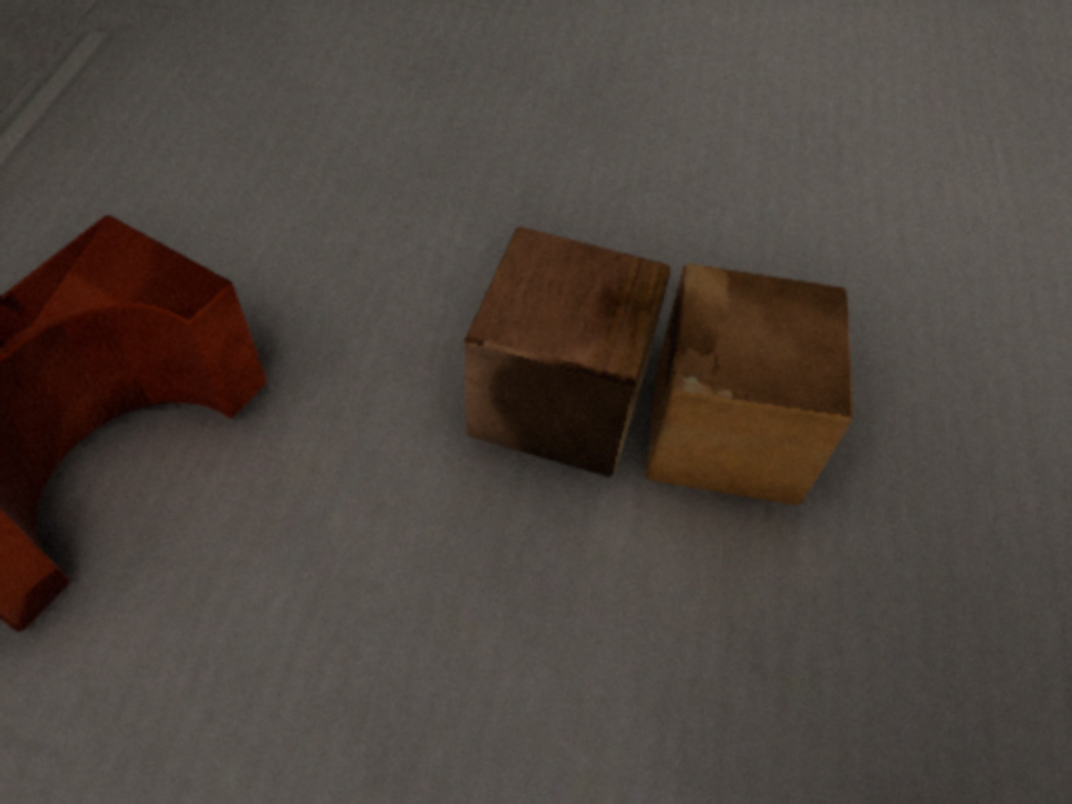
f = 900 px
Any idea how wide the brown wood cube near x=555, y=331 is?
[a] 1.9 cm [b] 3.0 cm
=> b
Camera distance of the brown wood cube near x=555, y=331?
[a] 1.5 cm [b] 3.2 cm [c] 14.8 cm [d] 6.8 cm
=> c
